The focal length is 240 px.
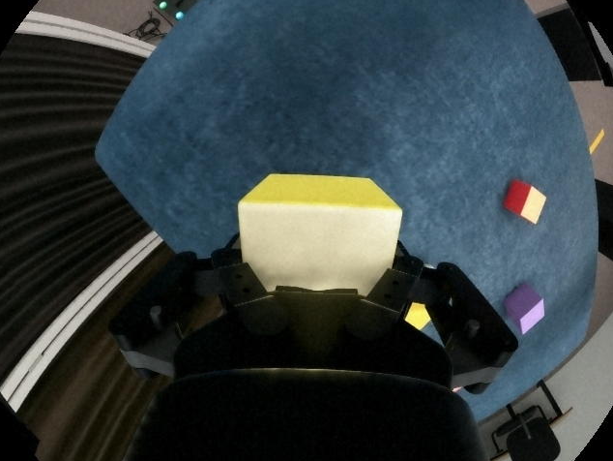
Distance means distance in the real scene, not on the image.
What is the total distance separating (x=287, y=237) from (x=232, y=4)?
0.821ft

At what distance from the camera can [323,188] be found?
127 mm

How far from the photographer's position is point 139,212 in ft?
0.837

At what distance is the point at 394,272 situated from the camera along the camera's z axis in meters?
0.087

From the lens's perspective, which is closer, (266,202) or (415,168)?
(266,202)

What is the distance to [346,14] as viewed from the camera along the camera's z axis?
0.549 feet

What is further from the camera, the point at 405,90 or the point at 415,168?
the point at 415,168

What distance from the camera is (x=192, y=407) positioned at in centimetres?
2.3

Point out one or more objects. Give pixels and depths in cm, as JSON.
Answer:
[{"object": "purple cube", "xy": [519, 306], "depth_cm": 25.2}]

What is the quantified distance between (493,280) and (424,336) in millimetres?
313

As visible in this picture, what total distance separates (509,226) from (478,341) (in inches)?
10.82

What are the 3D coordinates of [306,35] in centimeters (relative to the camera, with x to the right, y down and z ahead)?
(0.0, -18.5, 17.9)

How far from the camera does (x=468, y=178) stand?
223mm

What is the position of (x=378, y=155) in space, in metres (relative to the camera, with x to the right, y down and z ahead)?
(0.070, -0.073, 0.222)

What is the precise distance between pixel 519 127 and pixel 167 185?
1.381 ft

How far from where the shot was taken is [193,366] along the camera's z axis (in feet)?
0.170

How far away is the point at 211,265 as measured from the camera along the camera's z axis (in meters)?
0.108

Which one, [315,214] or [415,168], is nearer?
[315,214]
